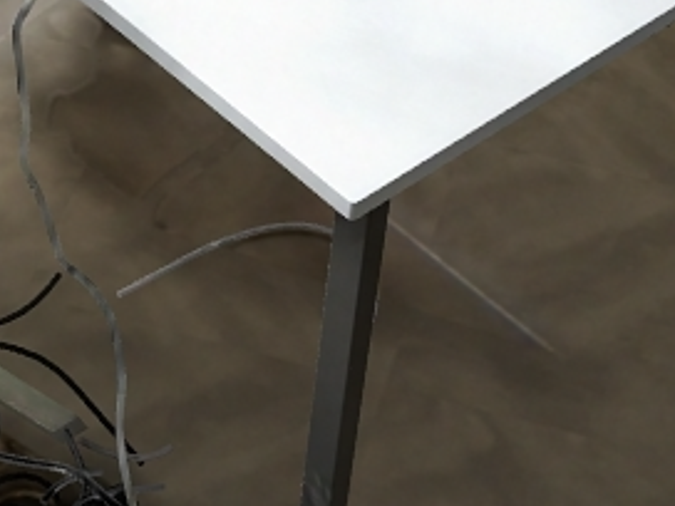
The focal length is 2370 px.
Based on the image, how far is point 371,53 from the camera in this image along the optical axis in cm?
213.0

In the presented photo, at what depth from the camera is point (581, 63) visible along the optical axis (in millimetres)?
2145

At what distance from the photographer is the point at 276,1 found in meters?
2.169

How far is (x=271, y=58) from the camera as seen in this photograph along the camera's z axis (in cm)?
211.4

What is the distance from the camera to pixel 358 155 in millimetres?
2037

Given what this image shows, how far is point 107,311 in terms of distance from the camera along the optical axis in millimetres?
2476

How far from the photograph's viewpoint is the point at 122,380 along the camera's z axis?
2463 mm

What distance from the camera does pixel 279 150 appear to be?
6.707 feet
